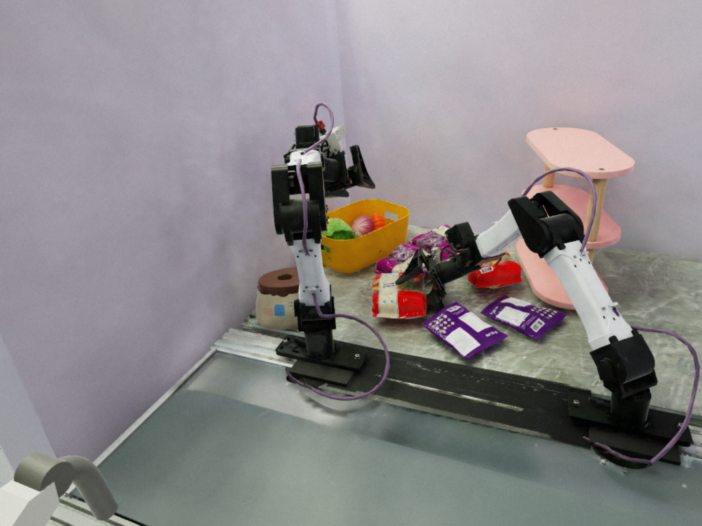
<question>Depth estimate for point column 506, row 374, please.</question>
<answer>1087 millimetres</answer>
<question>I want to know how far the flat purple candy bag at column 463, row 330 is from the camera.</question>
<answer>1187 millimetres</answer>
<question>Does the camera see point column 238, row 103 at a greater distance than point column 505, row 472? Reply YES or NO.</question>
<answer>YES</answer>
<question>Give me the range from the camera to point column 186, row 436.</question>
<answer>1000 millimetres</answer>
<question>From where this photo was taken, how far away is point column 269, row 6?</question>
<answer>1301 millimetres</answer>
<question>Could you work out the distance between point column 506, row 374 and the flat purple candy bag at column 463, row 330?</question>
<answer>146 millimetres</answer>
